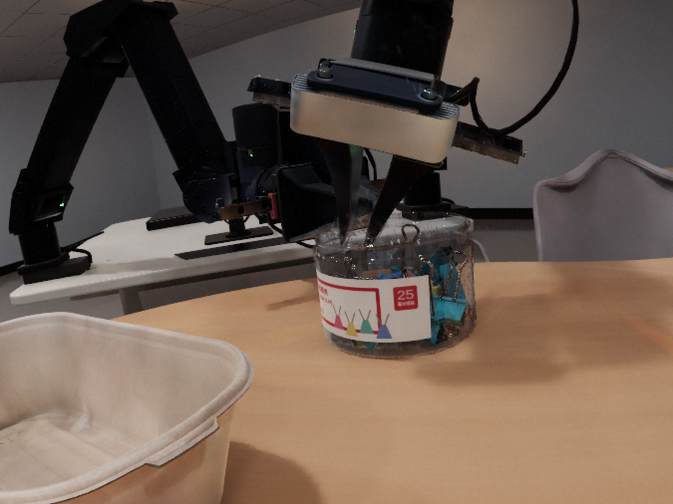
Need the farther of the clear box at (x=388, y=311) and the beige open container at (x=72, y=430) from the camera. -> clear box
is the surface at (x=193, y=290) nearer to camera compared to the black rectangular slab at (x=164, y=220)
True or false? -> true
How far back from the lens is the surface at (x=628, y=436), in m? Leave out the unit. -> 0.173
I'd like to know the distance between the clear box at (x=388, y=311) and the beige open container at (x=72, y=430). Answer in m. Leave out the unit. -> 0.179
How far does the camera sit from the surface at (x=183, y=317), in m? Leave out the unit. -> 0.400
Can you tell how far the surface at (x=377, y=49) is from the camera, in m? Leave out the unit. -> 0.270
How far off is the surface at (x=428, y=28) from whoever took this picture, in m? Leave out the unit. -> 0.265
